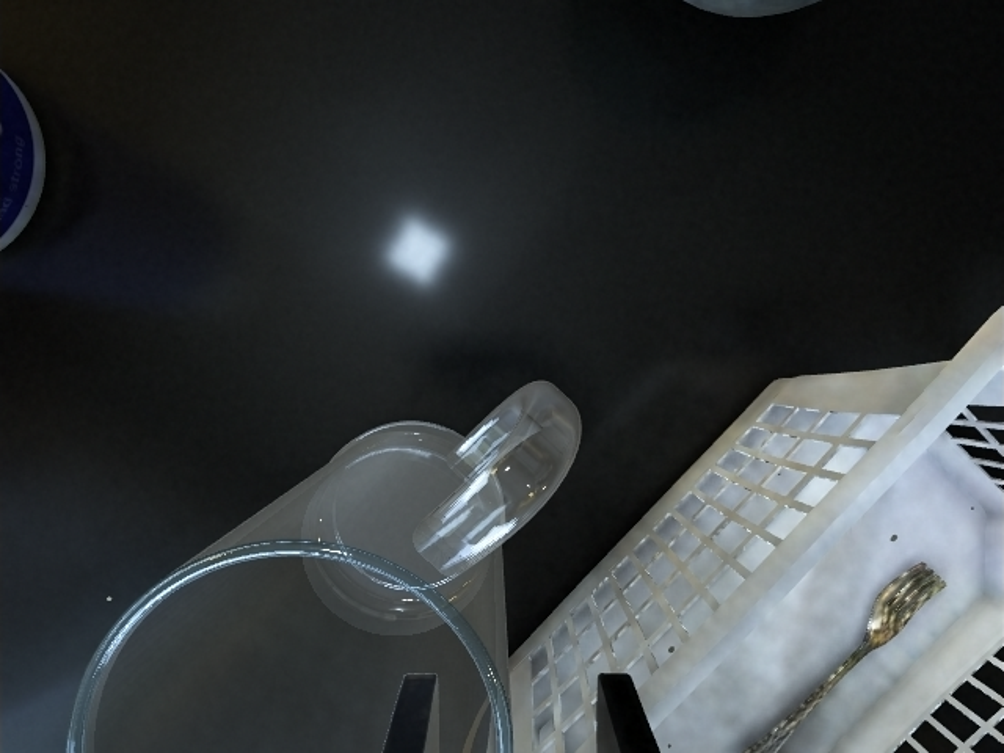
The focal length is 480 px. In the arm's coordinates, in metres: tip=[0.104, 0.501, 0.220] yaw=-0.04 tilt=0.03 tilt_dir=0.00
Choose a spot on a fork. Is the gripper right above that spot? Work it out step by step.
Fork: pixel (887, 623)
Going straight down, the gripper lands at: (502, 523)
Gap right in the image ≈ 0.196 m
Gap up in the image ≈ -0.058 m
Image right, in the arm's axes = (cos(yaw), sin(yaw)) = (cos(-0.04), sin(-0.04)) = (0.999, -0.040)
Image up, in the arm's axes = (-sin(yaw), cos(yaw)) = (0.040, 0.999)
Move = gap right × image right + gap up × image up = 0.196 × (0.999, -0.040) + (-0.058) × (0.040, 0.999) = (0.193, -0.066) m
Target = tip + move = (0.104, 0.501) + (0.193, -0.066) = (0.297, 0.435) m
Distance to move = √(0.193² + (-0.066)²) = 0.204 m
Lined up (within 0.02 m)? 0.204 ≥ 0.02, so no
